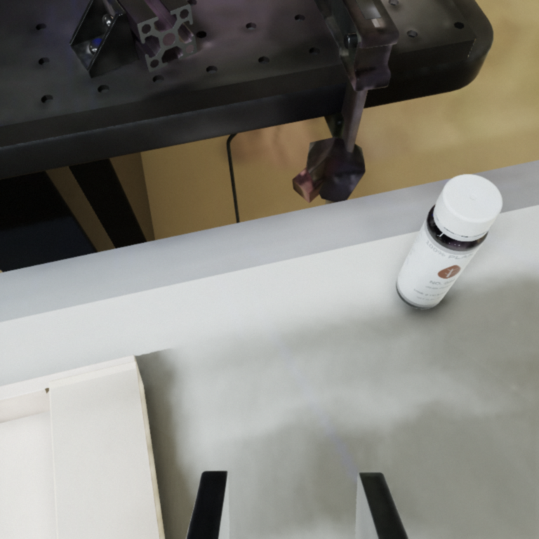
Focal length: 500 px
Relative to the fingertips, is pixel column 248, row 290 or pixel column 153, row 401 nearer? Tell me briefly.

It would be pixel column 153, row 401.

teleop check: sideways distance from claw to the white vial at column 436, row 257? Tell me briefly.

0.062 meters right, roughly.

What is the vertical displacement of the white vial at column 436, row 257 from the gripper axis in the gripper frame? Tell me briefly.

Move 0.059 meters up.

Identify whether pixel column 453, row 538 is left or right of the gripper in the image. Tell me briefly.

Should be right.

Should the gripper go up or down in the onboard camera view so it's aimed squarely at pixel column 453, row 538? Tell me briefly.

The answer is down.

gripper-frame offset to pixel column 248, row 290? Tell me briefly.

Move 0.017 meters left, 0.035 meters up and 0.119 meters forward.

